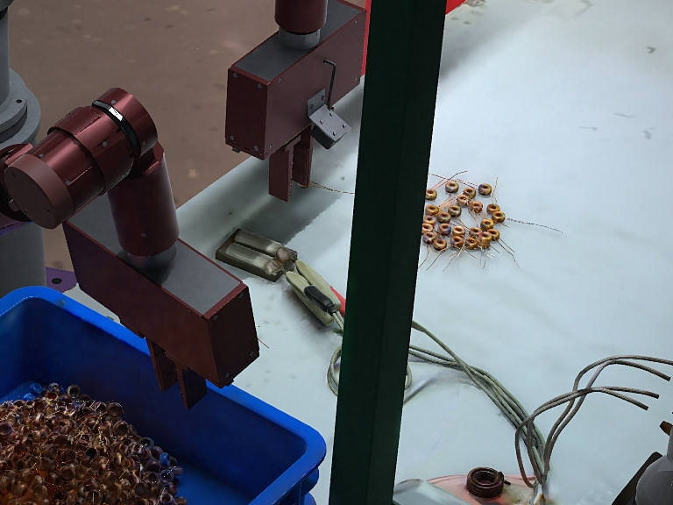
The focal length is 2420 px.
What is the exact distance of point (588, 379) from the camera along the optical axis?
217.2 cm

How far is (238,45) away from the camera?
3.879 metres

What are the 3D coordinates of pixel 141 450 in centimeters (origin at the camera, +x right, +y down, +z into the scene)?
(-16.1, 16.3, 200.2)

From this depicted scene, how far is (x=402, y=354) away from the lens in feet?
6.127

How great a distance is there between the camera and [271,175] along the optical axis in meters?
2.278

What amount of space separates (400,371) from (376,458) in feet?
0.272

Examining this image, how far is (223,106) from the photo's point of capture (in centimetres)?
374.2

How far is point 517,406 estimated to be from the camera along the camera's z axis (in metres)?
2.137

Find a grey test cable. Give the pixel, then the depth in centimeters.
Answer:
(621, 356), 200.1 centimeters

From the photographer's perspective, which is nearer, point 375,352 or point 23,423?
point 375,352

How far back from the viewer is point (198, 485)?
2028 mm

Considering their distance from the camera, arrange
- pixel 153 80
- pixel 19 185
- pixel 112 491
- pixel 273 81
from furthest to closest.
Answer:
1. pixel 153 80
2. pixel 273 81
3. pixel 112 491
4. pixel 19 185

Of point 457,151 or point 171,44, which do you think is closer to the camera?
point 457,151

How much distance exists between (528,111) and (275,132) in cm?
40.5

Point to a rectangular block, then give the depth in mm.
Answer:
[262, 257], 2256 mm

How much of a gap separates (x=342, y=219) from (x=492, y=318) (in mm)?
196

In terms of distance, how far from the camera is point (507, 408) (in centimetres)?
212.6

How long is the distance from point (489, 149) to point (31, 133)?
1.511ft

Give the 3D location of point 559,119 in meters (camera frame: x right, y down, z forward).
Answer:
(0.229, -0.137, 2.488)

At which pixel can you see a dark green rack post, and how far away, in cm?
[386,339], 183.3 cm
